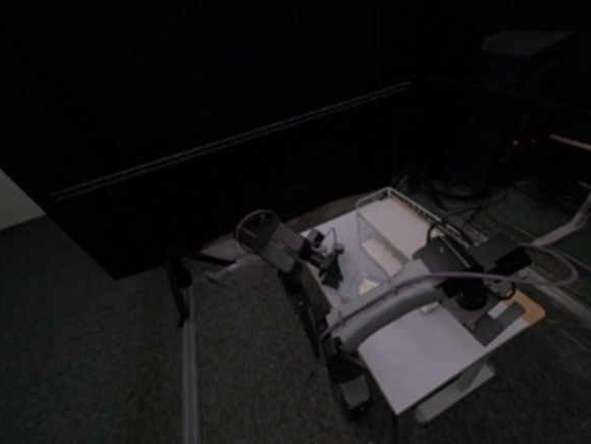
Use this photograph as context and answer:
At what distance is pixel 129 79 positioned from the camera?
1.550 m

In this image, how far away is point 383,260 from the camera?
3.440ft

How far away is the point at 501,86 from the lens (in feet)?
5.313

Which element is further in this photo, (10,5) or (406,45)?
(406,45)

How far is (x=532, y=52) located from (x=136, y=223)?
8.213 feet

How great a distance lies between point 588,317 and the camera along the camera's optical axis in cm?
123.2

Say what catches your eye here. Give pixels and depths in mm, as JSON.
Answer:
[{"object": "shelf board", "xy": [399, 223], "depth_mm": 934}]

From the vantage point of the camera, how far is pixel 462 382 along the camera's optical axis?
108.6cm

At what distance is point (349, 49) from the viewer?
5.591ft

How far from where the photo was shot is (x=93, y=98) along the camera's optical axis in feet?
5.047

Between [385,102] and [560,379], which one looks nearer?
[560,379]

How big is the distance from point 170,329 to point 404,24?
2.574 m

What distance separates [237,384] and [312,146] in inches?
64.76

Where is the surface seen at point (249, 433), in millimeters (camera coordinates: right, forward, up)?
(-205, 1258, -985)

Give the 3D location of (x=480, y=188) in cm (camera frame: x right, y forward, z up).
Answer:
(153.3, 205.1, 27.4)

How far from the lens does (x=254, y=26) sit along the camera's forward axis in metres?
1.548

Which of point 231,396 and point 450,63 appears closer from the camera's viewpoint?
point 231,396

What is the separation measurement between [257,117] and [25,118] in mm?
1206
